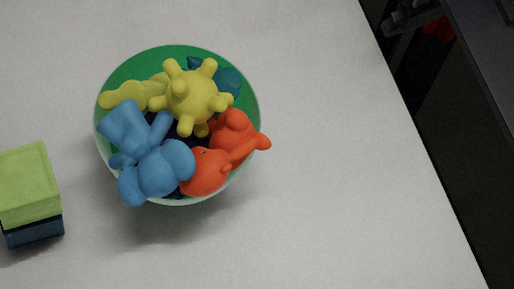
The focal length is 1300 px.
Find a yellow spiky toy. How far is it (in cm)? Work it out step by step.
Location: (189, 96)
Endpoints: (171, 114), (216, 61)
Apparent span = sqrt((216 - 171)**2 + (114 - 61)**2) = 70 px
Real span ~ 6.1 cm
Distance = focal length * real span / apparent span = 1300 * 6.1 / 70 = 113.3 cm
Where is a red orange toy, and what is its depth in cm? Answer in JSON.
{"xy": [215, 166], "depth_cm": 112.5}
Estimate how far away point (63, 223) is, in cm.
121.3
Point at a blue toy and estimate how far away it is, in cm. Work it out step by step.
Location: (129, 126)
Endpoints: (129, 98), (164, 196)
Apparent span = sqrt((164 - 129)**2 + (196 - 98)**2) = 104 px
Real span ~ 9.2 cm
Distance = focal length * real span / apparent span = 1300 * 9.2 / 104 = 115.0 cm
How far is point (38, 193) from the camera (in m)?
1.108
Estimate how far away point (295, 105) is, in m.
1.276
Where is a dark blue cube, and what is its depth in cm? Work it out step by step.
Location: (39, 228)
Endpoints: (3, 235), (64, 226)
Apparent span = sqrt((64 - 3)**2 + (235 - 226)**2) = 62 px
Real span ~ 5.8 cm
Distance = focal length * real span / apparent span = 1300 * 5.8 / 62 = 121.6 cm
